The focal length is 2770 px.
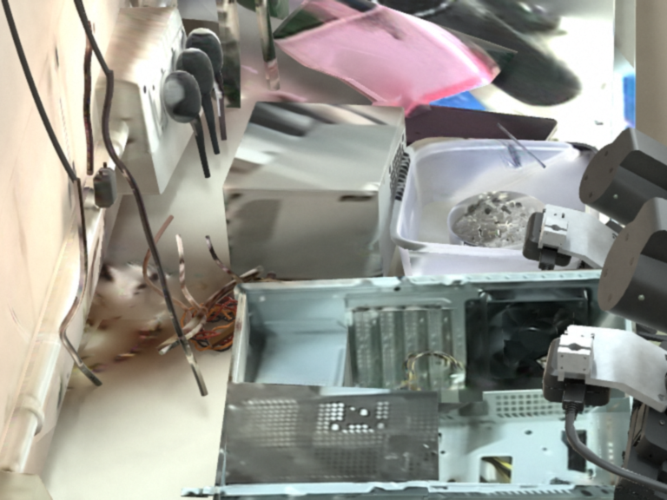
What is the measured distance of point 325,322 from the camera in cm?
230.5

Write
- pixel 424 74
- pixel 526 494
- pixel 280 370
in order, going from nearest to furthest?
pixel 526 494
pixel 280 370
pixel 424 74

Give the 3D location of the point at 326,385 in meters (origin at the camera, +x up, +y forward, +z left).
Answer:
(-0.110, 2.239, 0.005)

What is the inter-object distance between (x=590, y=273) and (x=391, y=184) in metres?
0.339

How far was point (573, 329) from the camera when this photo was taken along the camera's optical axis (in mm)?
1730

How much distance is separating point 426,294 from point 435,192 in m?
0.383

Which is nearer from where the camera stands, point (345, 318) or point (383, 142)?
point (345, 318)

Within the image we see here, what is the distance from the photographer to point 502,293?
2272 mm

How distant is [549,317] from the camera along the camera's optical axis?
2.288 meters

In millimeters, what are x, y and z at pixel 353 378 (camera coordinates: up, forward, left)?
(-108, 2337, -16)

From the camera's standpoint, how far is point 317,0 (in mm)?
2891

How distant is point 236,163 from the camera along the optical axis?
100.17 inches

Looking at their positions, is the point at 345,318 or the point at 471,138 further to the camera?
the point at 471,138

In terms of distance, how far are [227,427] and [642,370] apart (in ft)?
1.694

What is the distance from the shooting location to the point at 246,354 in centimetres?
227.2

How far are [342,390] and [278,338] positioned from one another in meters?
0.131

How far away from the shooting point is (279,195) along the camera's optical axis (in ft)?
8.228
